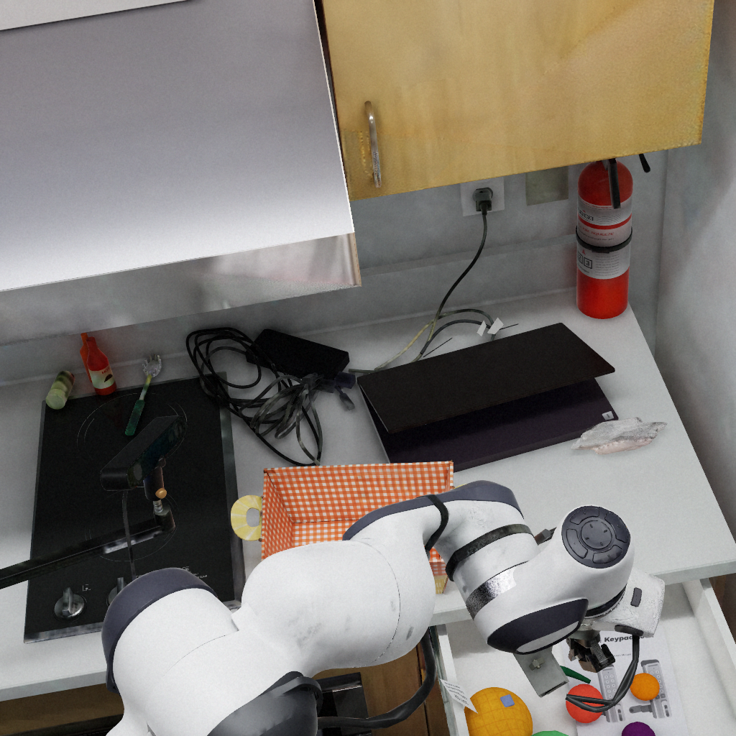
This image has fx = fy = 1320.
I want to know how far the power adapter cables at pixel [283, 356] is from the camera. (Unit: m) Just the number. 2.16
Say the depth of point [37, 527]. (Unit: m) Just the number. 1.97
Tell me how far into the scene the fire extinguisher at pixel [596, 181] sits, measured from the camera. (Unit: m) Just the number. 2.00
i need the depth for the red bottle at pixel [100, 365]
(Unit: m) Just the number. 2.13
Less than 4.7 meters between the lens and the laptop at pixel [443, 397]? yes
